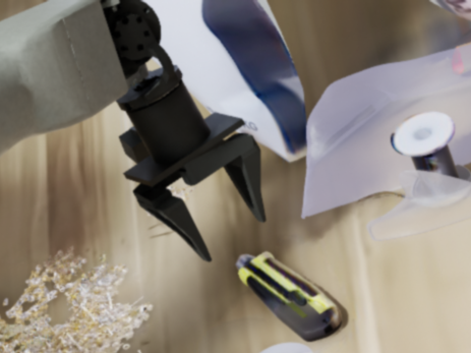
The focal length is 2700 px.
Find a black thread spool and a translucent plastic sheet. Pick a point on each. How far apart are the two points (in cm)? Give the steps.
Black thread spool: pixel (428, 130), depth ~ 246.8 cm
Translucent plastic sheet: pixel (356, 125), depth ~ 257.2 cm
Gap in the image plane ~ 6.6 cm
Depth gap = 257.2 - 246.8 = 10.4 cm
Straight-line distance = sqrt(gap in the image plane**2 + depth gap**2) = sqrt(6.6**2 + 10.4**2) = 12.3 cm
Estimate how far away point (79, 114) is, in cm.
225.2
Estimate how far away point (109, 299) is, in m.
2.51
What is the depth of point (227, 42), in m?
2.52
